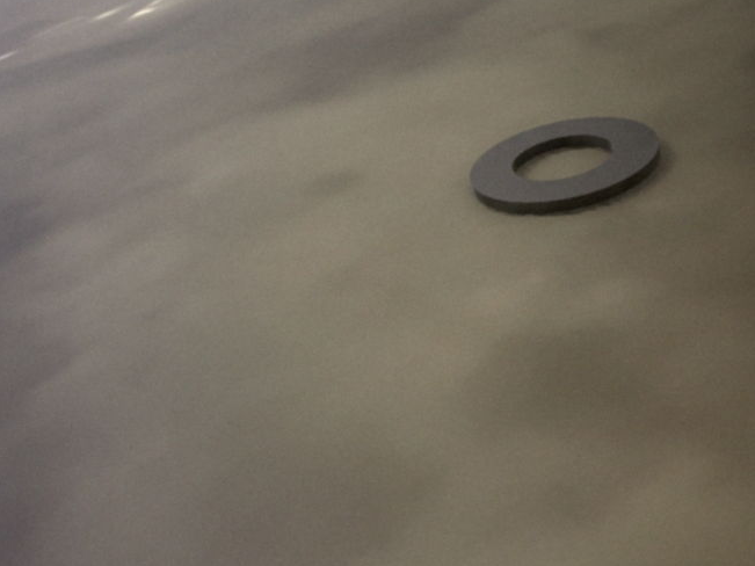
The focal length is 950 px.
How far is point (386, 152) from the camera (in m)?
0.271
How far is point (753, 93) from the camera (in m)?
0.239
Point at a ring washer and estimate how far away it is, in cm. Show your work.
Pixel: (585, 188)
Endpoints: (472, 186), (659, 144)
Apparent size = √((659 − 472)² + (186 − 144)²) = 192 px
Physical size ≈ 4.4 cm
Distance from the camera = focal length × physical size ÷ apparent size = 950 × 4.4 ÷ 192 = 21.8 cm
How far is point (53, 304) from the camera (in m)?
0.242
